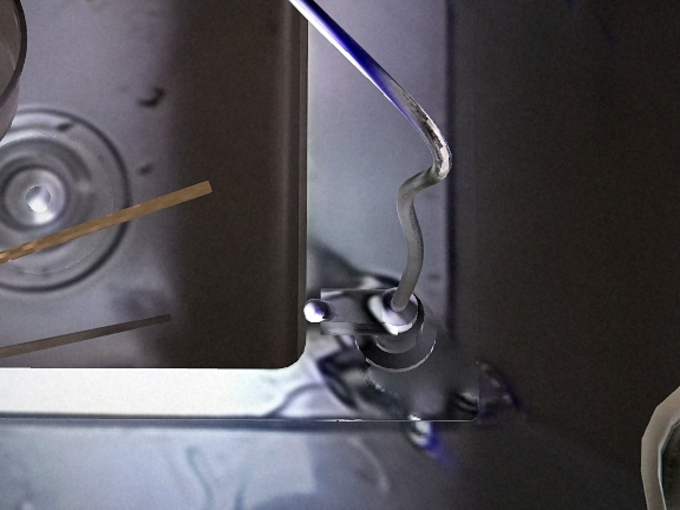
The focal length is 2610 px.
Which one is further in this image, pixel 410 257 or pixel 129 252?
pixel 129 252

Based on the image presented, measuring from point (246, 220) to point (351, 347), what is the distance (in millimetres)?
254

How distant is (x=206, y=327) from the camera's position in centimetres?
147.4

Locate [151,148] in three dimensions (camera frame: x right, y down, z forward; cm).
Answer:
(-10.9, -6.2, 150.7)

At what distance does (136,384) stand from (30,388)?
2.01 inches

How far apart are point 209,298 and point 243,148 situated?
9.3 centimetres

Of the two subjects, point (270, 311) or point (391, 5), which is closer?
point (391, 5)

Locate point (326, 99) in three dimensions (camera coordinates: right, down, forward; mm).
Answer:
(-7, -77, 1296)

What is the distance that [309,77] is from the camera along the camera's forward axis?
4.264 feet

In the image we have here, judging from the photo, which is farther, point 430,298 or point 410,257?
point 430,298

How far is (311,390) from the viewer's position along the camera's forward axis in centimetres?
125.0

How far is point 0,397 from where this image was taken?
1247 millimetres

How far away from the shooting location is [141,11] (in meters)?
1.534

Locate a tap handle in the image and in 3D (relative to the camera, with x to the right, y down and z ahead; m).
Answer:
(360, 316), at (0.010, 0.029, 1.216)

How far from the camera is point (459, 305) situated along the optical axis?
1.263m

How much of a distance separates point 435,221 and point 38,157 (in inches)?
12.52

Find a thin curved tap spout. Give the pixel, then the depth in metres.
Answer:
(437, 171), 1.066 metres

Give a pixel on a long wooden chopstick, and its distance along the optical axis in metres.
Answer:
[53,237], 1.480 metres

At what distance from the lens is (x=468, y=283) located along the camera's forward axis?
4.156 ft

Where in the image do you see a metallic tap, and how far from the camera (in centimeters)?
(418, 344), 124.9 centimeters

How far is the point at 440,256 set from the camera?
1271mm
